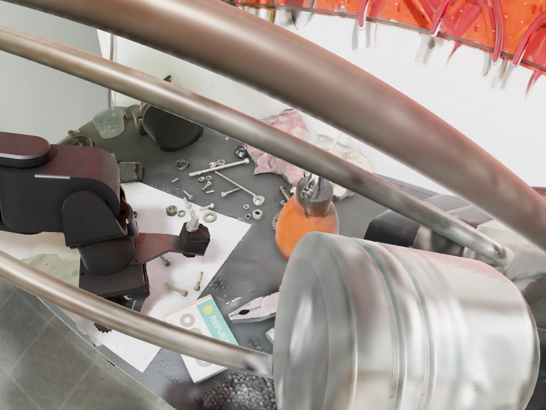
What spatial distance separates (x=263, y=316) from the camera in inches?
16.23

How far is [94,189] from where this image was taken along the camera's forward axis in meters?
0.251

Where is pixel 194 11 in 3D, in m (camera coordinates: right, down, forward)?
(-0.006, -0.015, 0.023)

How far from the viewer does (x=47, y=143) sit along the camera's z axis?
0.244 metres

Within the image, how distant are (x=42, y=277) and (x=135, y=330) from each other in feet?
0.083

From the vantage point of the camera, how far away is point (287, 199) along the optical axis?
1.888 feet

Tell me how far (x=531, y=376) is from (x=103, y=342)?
1.491 feet

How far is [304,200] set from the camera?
42.0cm

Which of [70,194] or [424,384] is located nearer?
[424,384]

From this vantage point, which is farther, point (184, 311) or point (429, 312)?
point (184, 311)

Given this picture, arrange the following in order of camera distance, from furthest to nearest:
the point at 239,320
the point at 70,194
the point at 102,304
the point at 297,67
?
1. the point at 239,320
2. the point at 70,194
3. the point at 102,304
4. the point at 297,67

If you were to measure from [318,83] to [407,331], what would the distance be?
0.122ft

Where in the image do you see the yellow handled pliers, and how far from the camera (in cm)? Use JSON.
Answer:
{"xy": [249, 313], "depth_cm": 41.4}

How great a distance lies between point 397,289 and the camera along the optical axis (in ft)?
0.164

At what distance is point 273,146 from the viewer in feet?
0.251

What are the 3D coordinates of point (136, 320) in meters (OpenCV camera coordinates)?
(-0.031, 0.027, 0.073)

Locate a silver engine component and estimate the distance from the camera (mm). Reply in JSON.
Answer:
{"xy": [380, 325], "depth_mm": 45}

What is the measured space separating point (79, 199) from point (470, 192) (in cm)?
26.9

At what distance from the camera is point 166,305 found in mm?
435
